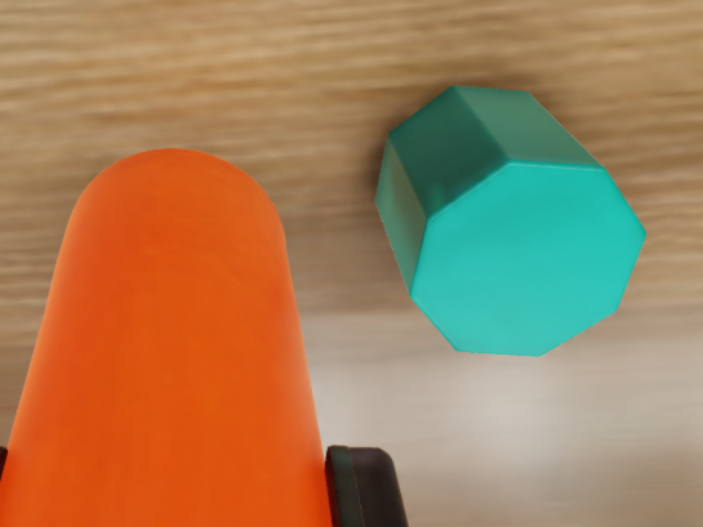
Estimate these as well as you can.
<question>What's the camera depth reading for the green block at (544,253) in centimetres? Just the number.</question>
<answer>14.4</answer>
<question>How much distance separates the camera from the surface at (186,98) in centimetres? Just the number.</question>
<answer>16.3</answer>
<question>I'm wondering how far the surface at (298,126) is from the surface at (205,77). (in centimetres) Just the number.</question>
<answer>2.1</answer>
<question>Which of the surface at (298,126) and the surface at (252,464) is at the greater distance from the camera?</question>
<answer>surface at (298,126)</answer>
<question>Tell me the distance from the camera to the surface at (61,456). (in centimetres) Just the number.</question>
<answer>6.8</answer>
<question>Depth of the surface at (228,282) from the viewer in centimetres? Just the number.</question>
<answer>9.4</answer>
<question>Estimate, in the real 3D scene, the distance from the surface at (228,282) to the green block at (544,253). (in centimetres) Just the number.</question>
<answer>6.9</answer>
